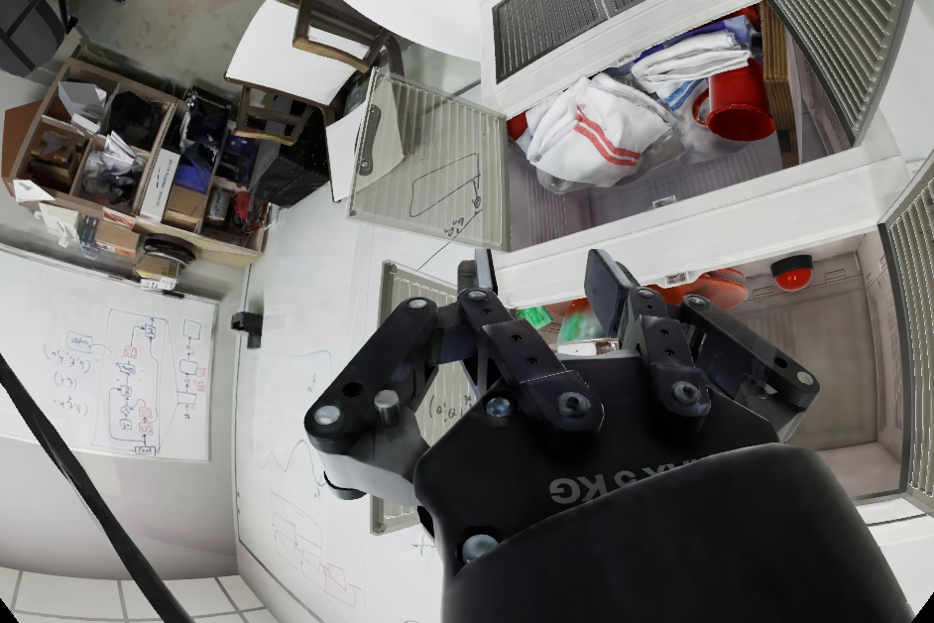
**Question:** Along the approach direction, how far must the gripper still advance to reach the brown wooden block at (774, 33)? Round it. Reply in plain English.
**Answer:** The approach-axis offset between the TCP and the brown wooden block at (774, 33) is 17 cm.

**Question:** Determine whether the white towel at (580, 145) is positioned to the right of the gripper in the frame. Return a boolean.
**Answer:** true

**Question:** Find the offset of the white folded cloth at (680, 60) from the fingertip point, expressed in the gripper frame. Round it. Reply in plain English.
**Answer:** Reaching the white folded cloth at (680, 60) means the fingers travel 22 cm right, 13 cm up and 26 cm forward.

